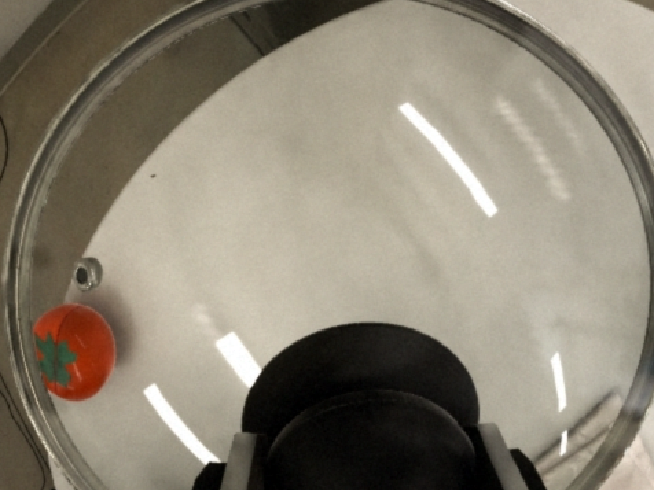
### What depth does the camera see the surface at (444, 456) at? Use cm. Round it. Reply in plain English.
7 cm from the camera.

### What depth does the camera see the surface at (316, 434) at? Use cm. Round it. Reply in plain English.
7 cm from the camera.

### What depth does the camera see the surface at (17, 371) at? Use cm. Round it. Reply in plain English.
11 cm from the camera.

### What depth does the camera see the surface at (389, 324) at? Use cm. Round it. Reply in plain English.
9 cm from the camera.

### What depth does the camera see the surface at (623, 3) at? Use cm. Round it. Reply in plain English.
19 cm from the camera.

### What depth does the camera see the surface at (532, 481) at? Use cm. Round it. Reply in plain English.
6 cm from the camera.

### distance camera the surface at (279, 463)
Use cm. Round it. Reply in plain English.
Looks like 7 cm.

